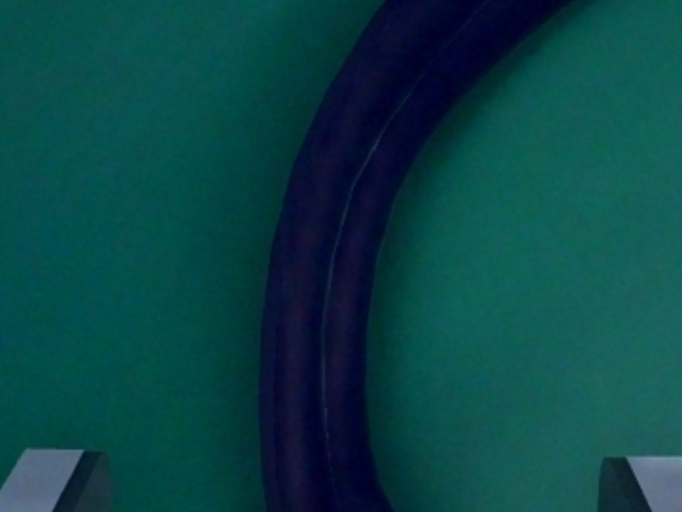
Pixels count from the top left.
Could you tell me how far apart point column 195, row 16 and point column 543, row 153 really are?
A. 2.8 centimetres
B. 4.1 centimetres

B

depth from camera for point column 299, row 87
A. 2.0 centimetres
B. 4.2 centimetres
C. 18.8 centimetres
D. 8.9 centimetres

C

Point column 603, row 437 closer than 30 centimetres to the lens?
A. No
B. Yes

B

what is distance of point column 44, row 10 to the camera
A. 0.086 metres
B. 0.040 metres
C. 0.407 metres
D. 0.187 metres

D

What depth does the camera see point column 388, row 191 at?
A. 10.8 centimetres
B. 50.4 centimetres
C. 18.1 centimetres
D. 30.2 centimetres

C

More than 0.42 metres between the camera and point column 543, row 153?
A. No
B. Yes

A

